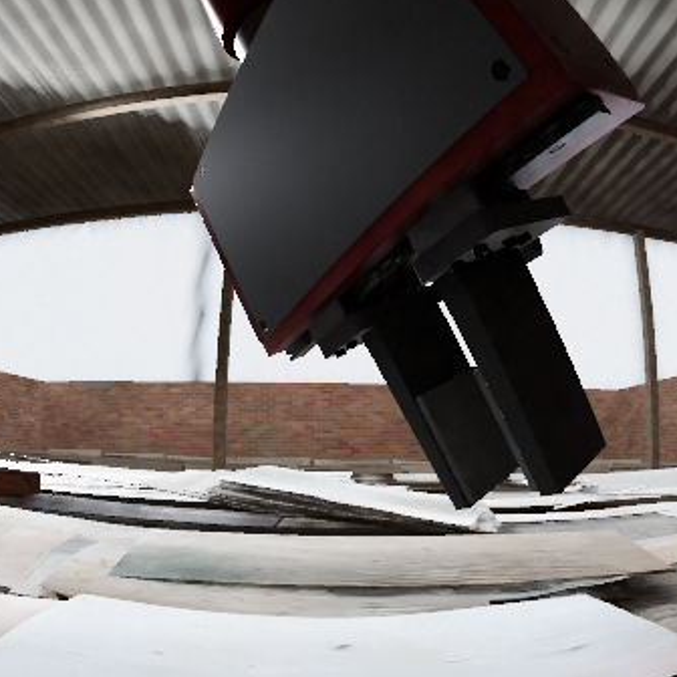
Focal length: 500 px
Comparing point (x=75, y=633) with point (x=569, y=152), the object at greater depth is point (x=75, y=633).
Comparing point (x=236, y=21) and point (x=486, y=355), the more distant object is point (x=236, y=21).
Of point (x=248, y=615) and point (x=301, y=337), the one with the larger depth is point (x=248, y=615).
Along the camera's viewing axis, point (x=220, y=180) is 180 millimeters out.
